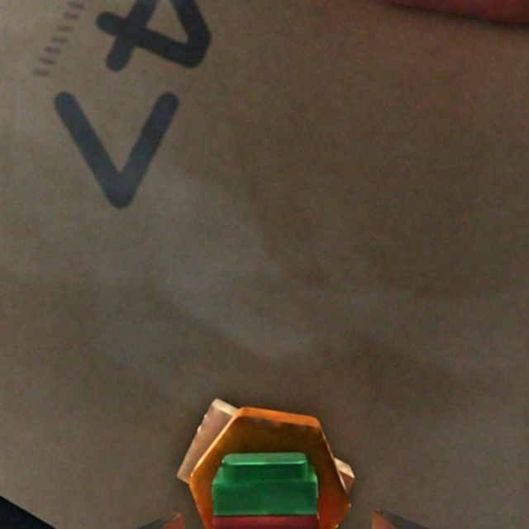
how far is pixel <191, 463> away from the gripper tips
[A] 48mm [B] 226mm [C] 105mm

A

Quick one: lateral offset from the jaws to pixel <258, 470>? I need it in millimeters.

Left 6mm

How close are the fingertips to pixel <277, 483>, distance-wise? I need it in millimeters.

11mm

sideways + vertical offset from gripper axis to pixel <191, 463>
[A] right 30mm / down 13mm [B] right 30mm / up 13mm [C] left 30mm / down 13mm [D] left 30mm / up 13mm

C

